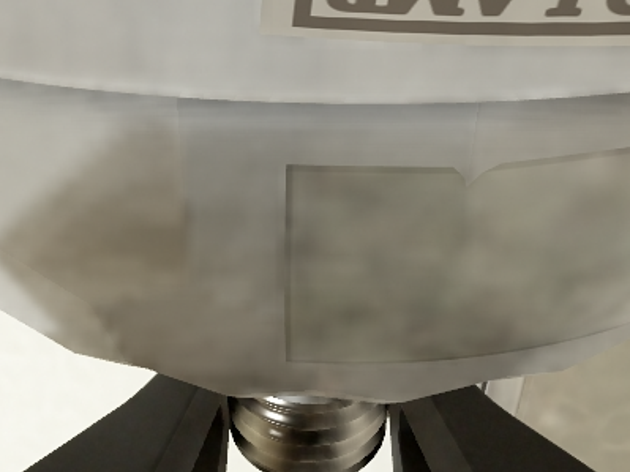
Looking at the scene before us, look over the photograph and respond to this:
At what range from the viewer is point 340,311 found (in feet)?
0.118

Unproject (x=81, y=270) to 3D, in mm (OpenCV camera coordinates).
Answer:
(-13, 2, 38)

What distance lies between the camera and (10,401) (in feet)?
0.667

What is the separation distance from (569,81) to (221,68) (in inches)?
0.52

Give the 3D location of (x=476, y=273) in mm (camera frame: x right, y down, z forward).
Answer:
(8, 2, 35)

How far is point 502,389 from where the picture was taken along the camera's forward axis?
19.8 cm

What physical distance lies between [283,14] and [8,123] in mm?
17

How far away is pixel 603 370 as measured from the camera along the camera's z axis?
0.640 feet

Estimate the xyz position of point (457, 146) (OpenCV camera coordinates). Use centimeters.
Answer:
(0.6, -0.4, 3.1)

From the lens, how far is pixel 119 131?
3.2 centimetres

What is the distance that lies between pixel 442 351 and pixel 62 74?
25 millimetres

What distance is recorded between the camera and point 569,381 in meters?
0.197

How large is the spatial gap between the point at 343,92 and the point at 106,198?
15 mm

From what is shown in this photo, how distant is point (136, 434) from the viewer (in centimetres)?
7.1

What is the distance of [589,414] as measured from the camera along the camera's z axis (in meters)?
0.199

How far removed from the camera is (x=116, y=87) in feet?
0.087
